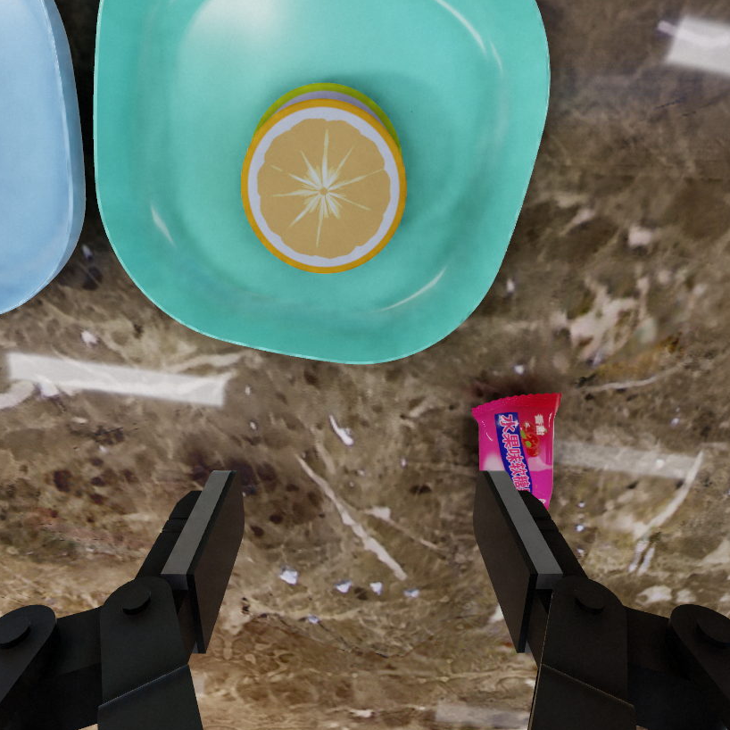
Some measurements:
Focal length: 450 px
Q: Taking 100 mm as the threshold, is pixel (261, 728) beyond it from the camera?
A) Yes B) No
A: A
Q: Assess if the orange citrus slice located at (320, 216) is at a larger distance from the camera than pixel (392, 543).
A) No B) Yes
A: A
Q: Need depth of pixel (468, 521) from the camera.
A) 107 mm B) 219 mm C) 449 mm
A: B
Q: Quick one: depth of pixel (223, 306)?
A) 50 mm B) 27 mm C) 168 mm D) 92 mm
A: C
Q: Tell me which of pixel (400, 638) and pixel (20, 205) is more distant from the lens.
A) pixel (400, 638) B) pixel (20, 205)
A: A
